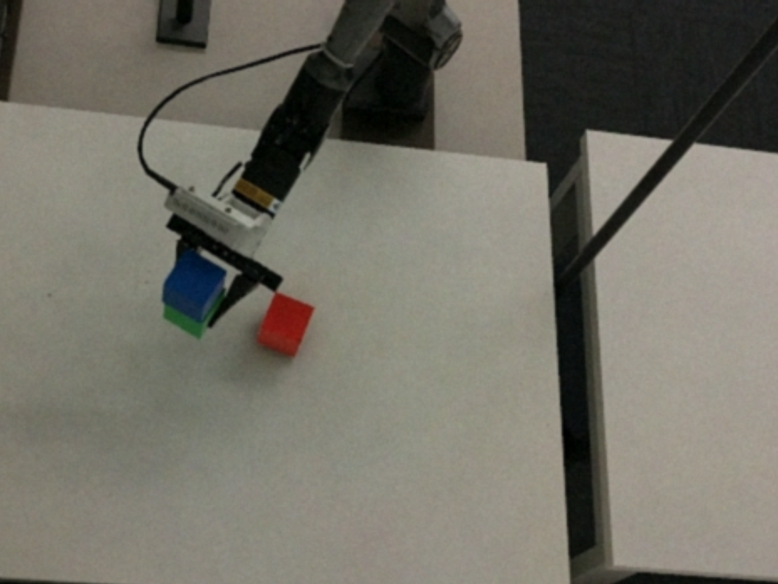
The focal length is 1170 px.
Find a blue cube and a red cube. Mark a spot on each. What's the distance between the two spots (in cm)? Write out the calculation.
Blue cube: pixel (195, 272), depth ≈ 125.6 cm
Red cube: pixel (289, 323), depth ≈ 138.0 cm
Gap in the image plane ≈ 11.2 cm
Depth gap = 138.0 - 125.6 = 12.4 cm
Straight-line distance = √(gap in the image plane² + depth gap²) = √(11.2² + 12.4²) = 16.7 cm
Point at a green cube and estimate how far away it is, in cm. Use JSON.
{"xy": [197, 333], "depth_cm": 132.3}
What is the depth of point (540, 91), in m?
2.546
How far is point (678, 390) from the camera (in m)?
1.483
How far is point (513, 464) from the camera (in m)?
1.411
